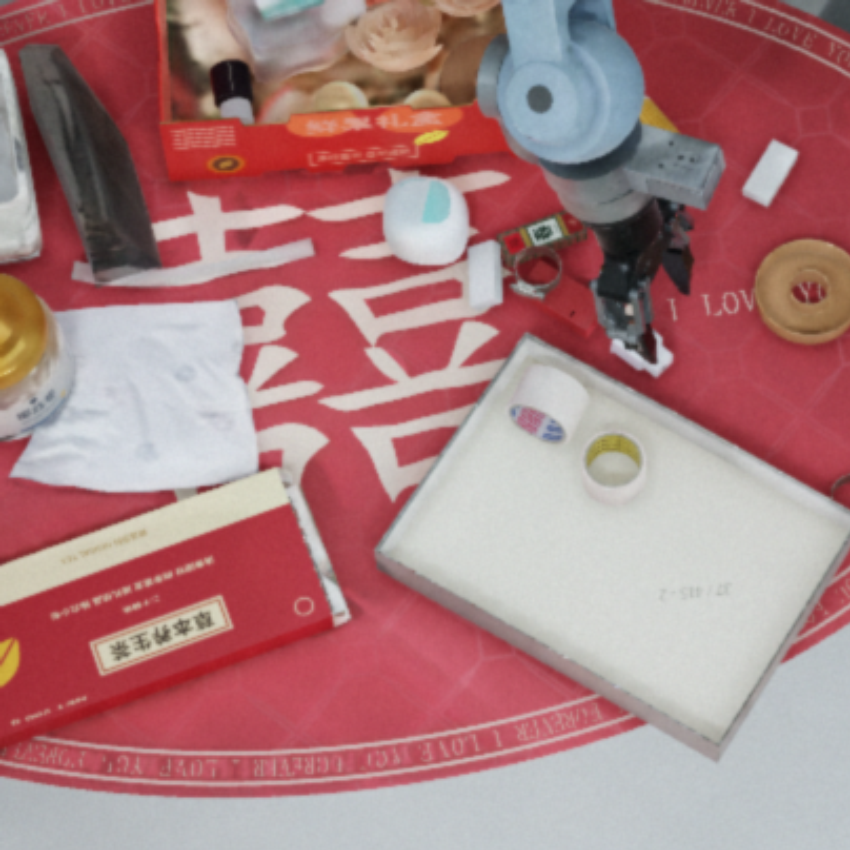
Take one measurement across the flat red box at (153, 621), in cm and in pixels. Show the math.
Real size ≈ 12.9 cm
Opposite edges: (118, 524), (177, 685)
Size in the image = √((177 − 118)² + (685 − 524)²) = 171 px
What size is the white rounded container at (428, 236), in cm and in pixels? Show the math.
Real size ≈ 6.6 cm
Opposite edges: (426, 176), (426, 264)
Size in the image = 264 − 176 = 88 px
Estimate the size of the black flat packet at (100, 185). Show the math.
Real size ≈ 19.0 cm
Opposite edges: (49, 44), (133, 275)
Size in the image = √((133 − 49)² + (275 − 44)²) = 246 px
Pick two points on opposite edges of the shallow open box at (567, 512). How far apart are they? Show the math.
Real size ≈ 29.7 cm
Opposite edges: (446, 443), (792, 641)
Size in the image = √((792 − 446)² + (641 − 443)²) = 399 px
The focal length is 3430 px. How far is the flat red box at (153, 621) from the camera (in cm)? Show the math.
Distance = focal length × real size / size in the image = 3430 × 12.9 / 171 = 258.8 cm
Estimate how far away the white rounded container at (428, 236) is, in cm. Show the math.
Distance = focal length × real size / size in the image = 3430 × 6.6 / 88 = 257.2 cm
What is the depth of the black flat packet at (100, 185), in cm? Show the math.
Distance = focal length × real size / size in the image = 3430 × 19.0 / 246 = 264.9 cm
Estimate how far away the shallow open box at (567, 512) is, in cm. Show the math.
Distance = focal length × real size / size in the image = 3430 × 29.7 / 399 = 255.3 cm
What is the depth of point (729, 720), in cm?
248.5
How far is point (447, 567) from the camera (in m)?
2.526
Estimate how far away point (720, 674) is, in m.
2.499
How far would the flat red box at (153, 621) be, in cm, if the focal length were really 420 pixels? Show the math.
Distance = focal length × real size / size in the image = 420 × 12.9 / 171 = 31.7 cm
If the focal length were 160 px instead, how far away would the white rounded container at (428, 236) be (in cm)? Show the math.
Distance = focal length × real size / size in the image = 160 × 6.6 / 88 = 12.0 cm
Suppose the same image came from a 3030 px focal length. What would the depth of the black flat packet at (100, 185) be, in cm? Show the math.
Distance = focal length × real size / size in the image = 3030 × 19.0 / 246 = 234.0 cm
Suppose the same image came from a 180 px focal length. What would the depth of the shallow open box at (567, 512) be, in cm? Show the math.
Distance = focal length × real size / size in the image = 180 × 29.7 / 399 = 13.4 cm
